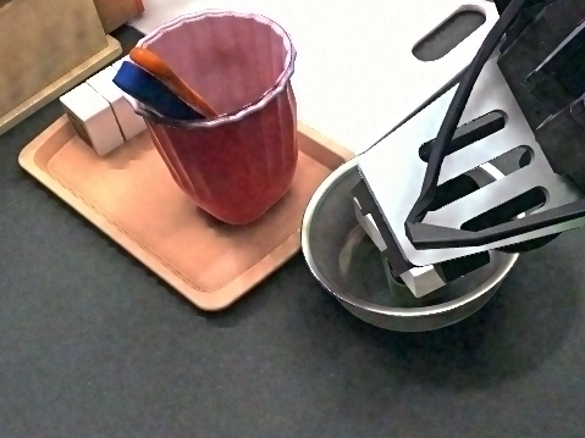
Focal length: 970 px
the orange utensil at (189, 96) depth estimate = 0.501 m
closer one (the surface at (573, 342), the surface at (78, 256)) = the surface at (573, 342)
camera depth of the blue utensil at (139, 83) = 0.486 m
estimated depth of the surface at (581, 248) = 0.573 m
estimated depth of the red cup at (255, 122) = 0.544 m
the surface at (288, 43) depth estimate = 0.556 m
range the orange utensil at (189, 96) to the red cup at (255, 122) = 0.054 m
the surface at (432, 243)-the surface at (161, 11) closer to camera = the surface at (432, 243)
